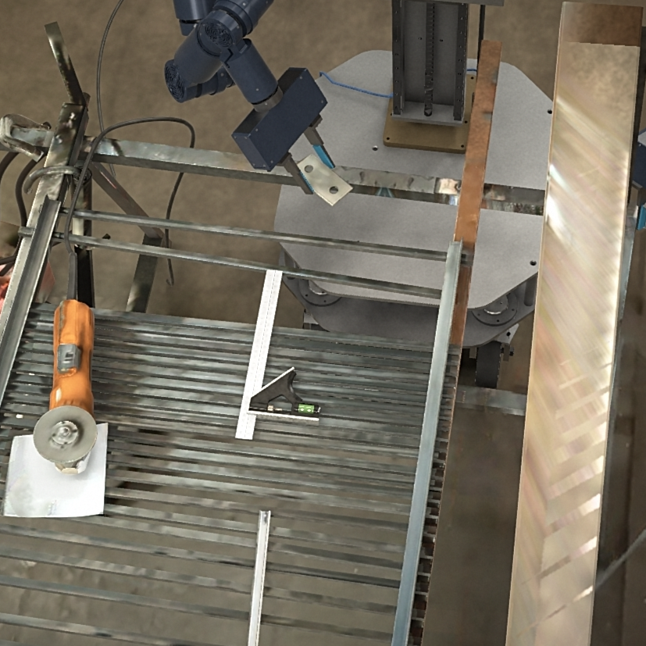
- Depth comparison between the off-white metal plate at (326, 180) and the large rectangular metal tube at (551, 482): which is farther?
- the off-white metal plate
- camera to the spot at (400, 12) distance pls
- 3.17 m
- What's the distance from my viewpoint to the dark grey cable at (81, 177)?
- 2.87 m
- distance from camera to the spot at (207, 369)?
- 2.68 m
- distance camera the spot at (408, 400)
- 2.64 m
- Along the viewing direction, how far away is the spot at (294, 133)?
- 2.76 m
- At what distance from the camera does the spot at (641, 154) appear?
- 2.59 m
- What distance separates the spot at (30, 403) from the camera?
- 2.66 m
